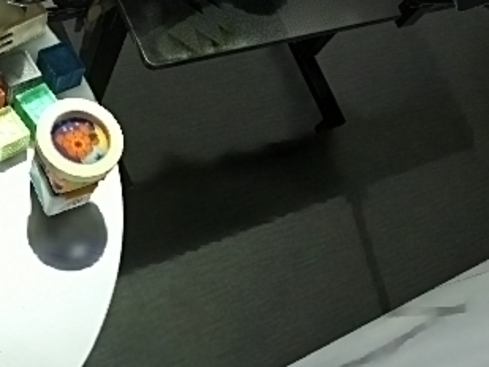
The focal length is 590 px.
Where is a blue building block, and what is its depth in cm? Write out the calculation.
Position in the image: (56, 75)
Opposite edges: (51, 46), (69, 88)
Size in pixels = √((69 - 51)² + (88 - 46)²) = 46 px
Actual size ≈ 7.0 cm
Distance from the camera = focal length × actual size / size in pixels = 590 × 7.0 / 46 = 89.8 cm
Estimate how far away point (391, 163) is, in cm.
220.2
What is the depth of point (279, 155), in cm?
201.8
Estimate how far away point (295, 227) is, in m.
1.962
